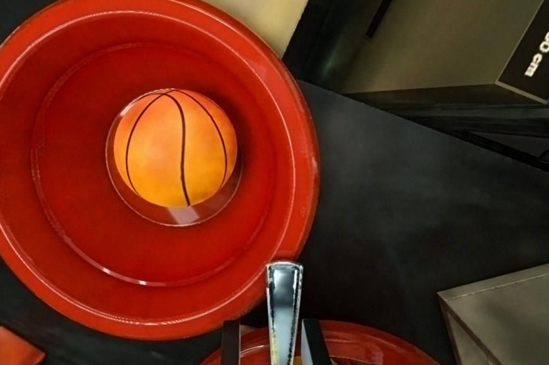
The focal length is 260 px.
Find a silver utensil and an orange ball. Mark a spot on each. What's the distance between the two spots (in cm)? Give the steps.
Silver utensil: pixel (284, 276), depth: about 12.0 cm
Orange ball: pixel (179, 164), depth: about 11.1 cm
Difference in the image plane: about 6.9 cm
Depth difference = 12.0 - 11.1 = 0.9 cm
Straight-line distance = sqrt(difference in the image plane^2 + depth difference^2) = sqrt(6.9^2 + 0.9^2) = 7.0 cm
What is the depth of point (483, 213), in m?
0.167
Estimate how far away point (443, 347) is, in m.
0.182
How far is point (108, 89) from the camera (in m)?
0.155
